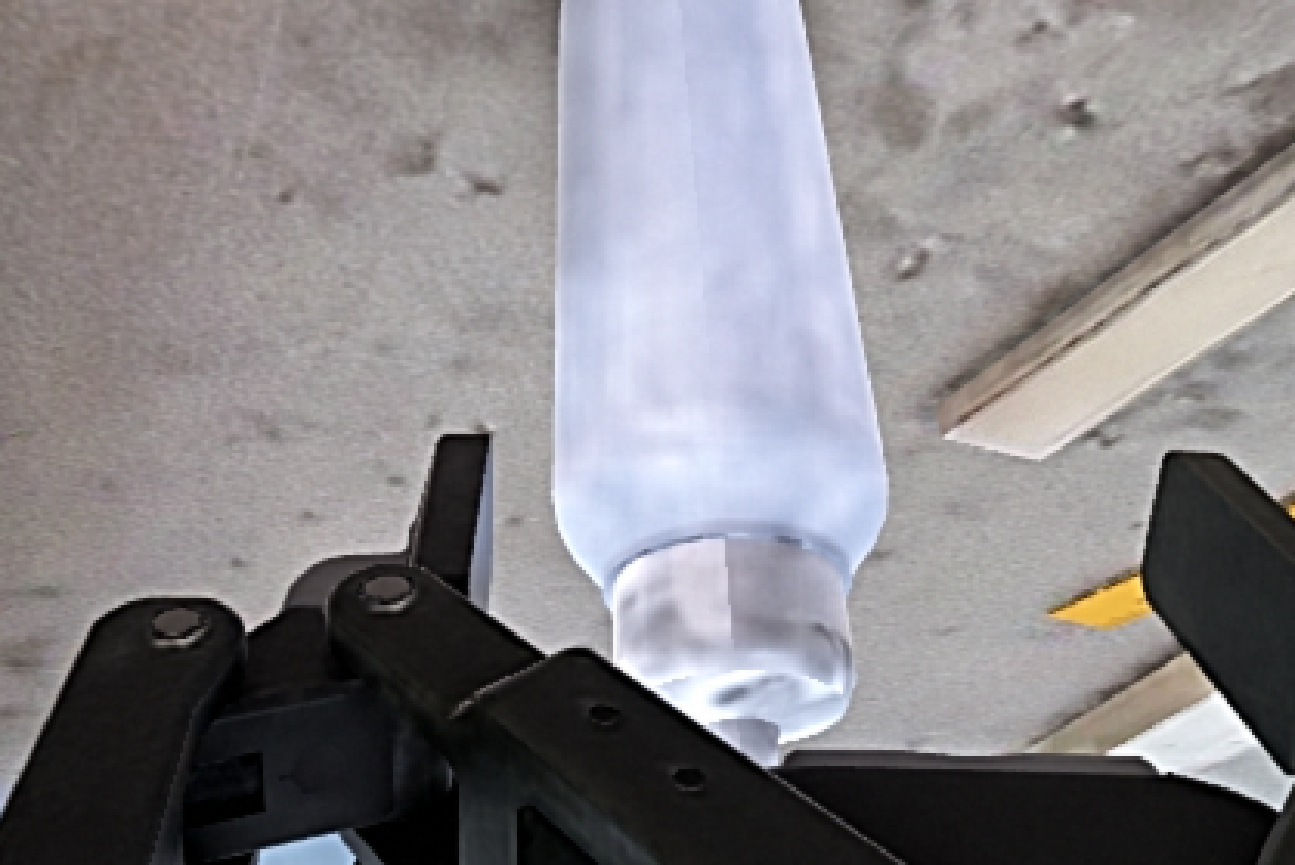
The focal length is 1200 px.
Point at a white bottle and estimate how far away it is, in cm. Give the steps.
Pixel: (748, 234)
Edge pixels: (558, 265), (845, 246)
Size in pixels = sqrt((845 - 558)**2 + (265 - 246)**2) = 288 px
Real size ~ 5.2 cm
Depth = focal length * real size / size in pixels = 1200 * 5.2 / 288 = 21.7 cm
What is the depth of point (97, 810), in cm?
8.5
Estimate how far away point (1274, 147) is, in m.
0.323
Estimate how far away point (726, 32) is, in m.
0.233
